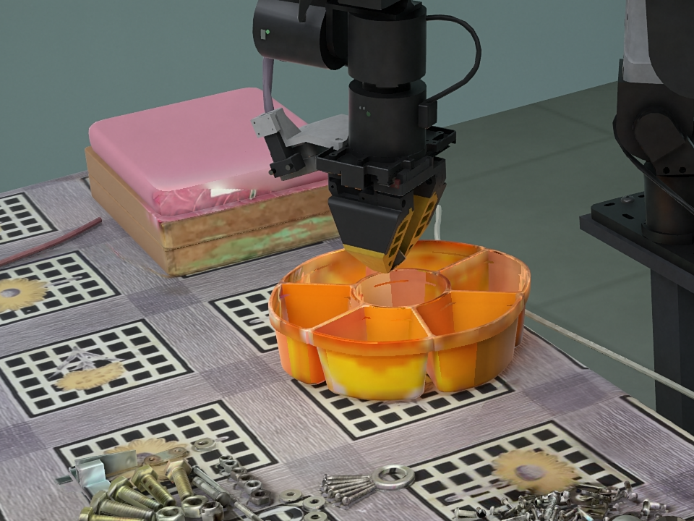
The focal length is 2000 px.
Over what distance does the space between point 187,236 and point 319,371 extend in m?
0.27

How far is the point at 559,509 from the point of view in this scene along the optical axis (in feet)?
4.25

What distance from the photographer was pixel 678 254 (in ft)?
5.34

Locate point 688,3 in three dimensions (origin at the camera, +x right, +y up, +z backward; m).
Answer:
(0.216, 0.163, -1.263)

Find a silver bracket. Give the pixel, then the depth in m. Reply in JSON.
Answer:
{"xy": [99, 467], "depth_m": 1.394}

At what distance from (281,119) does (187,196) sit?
246mm

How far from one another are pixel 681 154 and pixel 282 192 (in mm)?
357

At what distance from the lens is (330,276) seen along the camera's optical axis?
1.62 metres

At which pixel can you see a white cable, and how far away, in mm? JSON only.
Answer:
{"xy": [636, 367], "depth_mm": 1612}

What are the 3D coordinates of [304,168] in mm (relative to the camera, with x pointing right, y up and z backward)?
(-32, 69, -1511)

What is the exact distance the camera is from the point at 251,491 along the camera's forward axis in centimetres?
136.0

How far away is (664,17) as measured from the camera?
1.27 metres

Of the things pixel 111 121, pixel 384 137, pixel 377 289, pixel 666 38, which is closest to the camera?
pixel 666 38

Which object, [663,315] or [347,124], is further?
[663,315]

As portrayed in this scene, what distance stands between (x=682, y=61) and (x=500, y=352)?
304mm

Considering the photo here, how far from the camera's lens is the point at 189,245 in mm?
1726

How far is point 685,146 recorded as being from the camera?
1.61 meters

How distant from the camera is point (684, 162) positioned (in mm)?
1612

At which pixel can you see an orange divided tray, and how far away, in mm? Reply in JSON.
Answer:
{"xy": [408, 336], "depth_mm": 1507}

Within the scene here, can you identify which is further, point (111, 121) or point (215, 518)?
point (111, 121)

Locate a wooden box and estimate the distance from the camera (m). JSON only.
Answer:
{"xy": [179, 233], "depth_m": 1.717}
